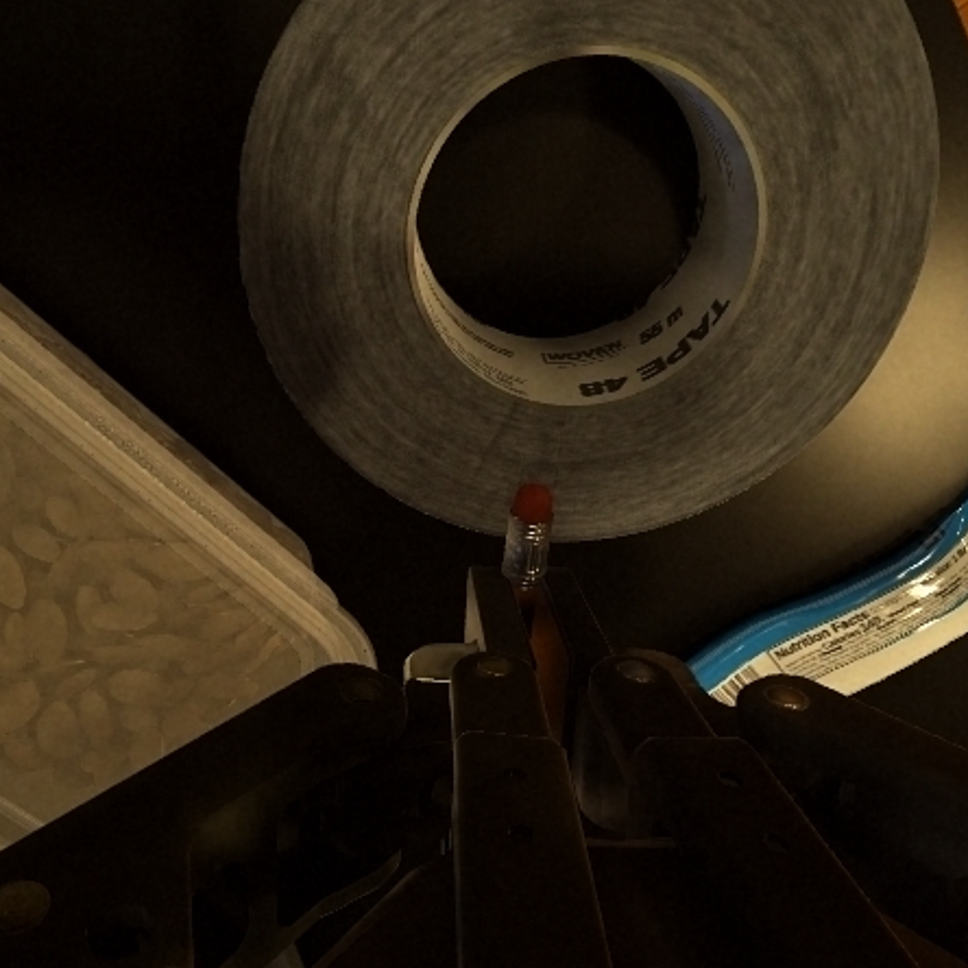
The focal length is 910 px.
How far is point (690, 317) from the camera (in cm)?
22.9
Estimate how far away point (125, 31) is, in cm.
23.0
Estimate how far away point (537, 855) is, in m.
0.081
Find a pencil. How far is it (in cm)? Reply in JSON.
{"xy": [533, 550], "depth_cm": 15.6}
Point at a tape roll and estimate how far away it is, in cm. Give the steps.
Position in the image: (360, 295)
Edges: (238, 248), (926, 248)
Size in pixels = 926 - 238 = 688 px
Real size: about 15.5 cm
Depth = focal length * real size / size in pixels = 910 * 15.5 / 688 = 20.5 cm
